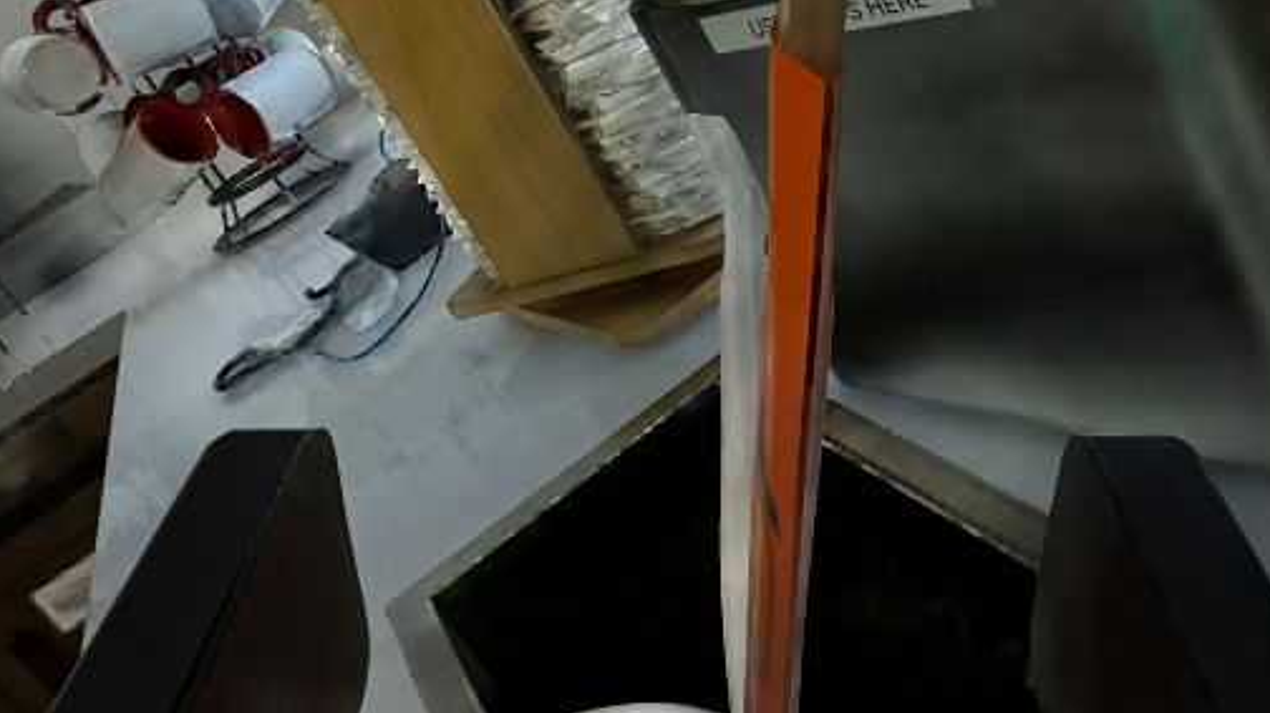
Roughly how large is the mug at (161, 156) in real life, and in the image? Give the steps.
Physical size: about 14.0 cm
Edges: (122, 216), (193, 108)
Size in the image = sqrt((193 - 122)^2 + (216 - 108)^2) = 129 px
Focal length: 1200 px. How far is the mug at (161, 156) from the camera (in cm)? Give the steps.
Distance = focal length * physical size / size in the image = 1200 * 14.0 / 129 = 130.2 cm
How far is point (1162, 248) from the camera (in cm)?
29.6
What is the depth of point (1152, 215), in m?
0.292
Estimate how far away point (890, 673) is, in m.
0.528
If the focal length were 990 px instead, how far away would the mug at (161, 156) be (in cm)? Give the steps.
Distance = focal length * physical size / size in the image = 990 * 14.0 / 129 = 107.4 cm
